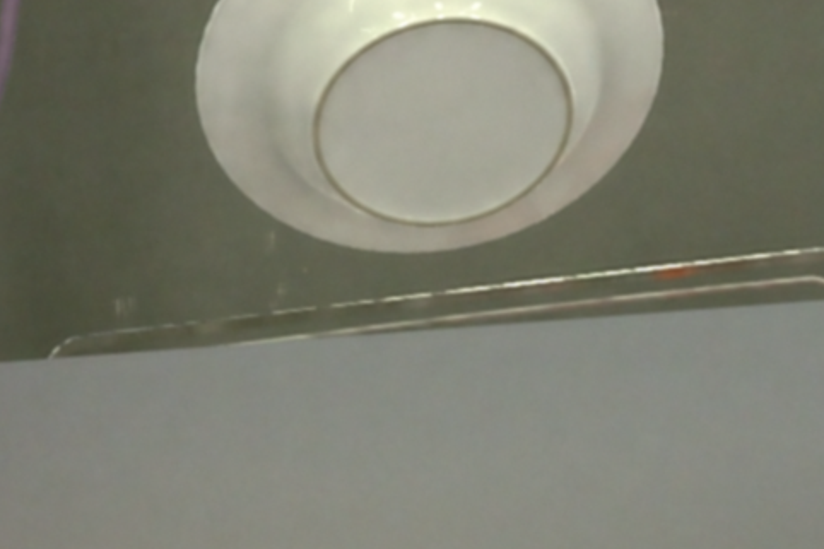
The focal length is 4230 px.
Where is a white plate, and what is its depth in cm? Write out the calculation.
Location: (417, 23)
Opposite edges: (197, 64), (661, 64)
Span in the image = 661 - 197 = 464 px
True span ≈ 21.1 cm
Depth = focal length * true span / span in the image = 4230 * 21.1 / 464 = 192.4 cm
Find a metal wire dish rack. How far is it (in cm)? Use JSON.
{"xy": [282, 315], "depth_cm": 203.6}
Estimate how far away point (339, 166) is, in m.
1.883
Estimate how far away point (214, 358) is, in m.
1.172
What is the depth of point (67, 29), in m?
2.223
